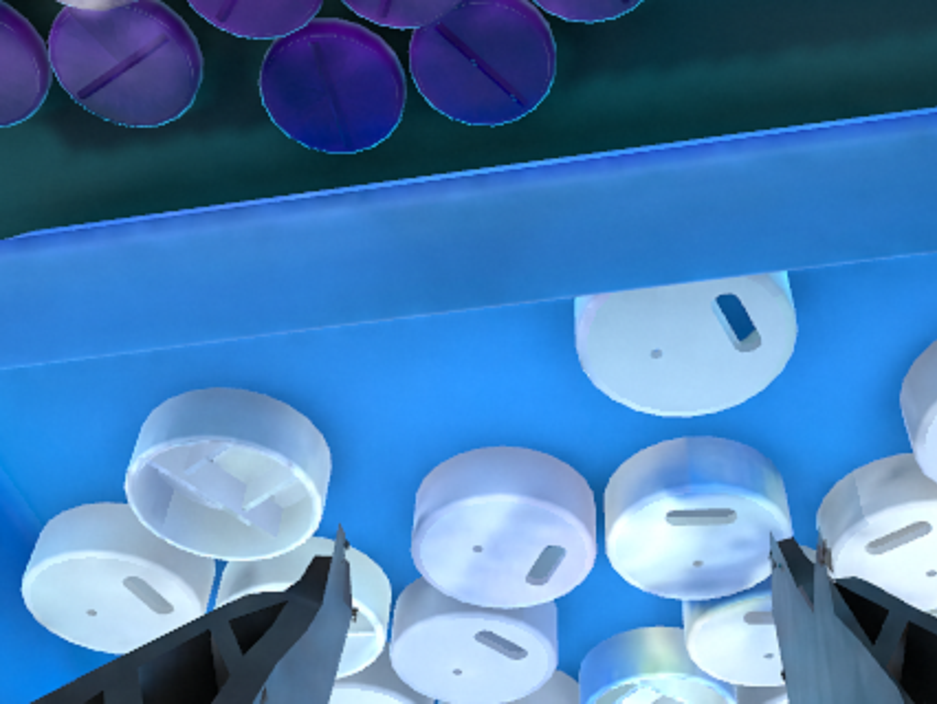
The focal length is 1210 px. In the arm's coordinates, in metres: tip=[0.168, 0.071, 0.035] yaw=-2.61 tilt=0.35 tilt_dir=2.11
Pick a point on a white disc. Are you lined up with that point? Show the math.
White disc: pixel (698, 485)
Where the gripper would land: (557, 192)
Offset right in the image ≈ 0.016 m
Offset up in the image ≈ -0.035 m
Image right, in the arm's axes = (cos(yaw), sin(yaw)) = (cos(-2.61), sin(-2.61)) = (-0.862, -0.507)
Image up, in the arm's axes = (-sin(yaw), cos(yaw)) = (0.507, -0.862)
Move = offset right × image right + offset up × image up = 0.016 × (-0.862, -0.507) + (-0.035) × (0.507, -0.862) = (-0.032, 0.022) m
Target = tip + move = (0.168, 0.071) + (-0.032, 0.022) = (0.136, 0.093) m
Distance to move = √((-0.032)² + 0.022²) = 0.039 m
Lined up (within 0.02 m)? 0.039 ≥ 0.02, so no
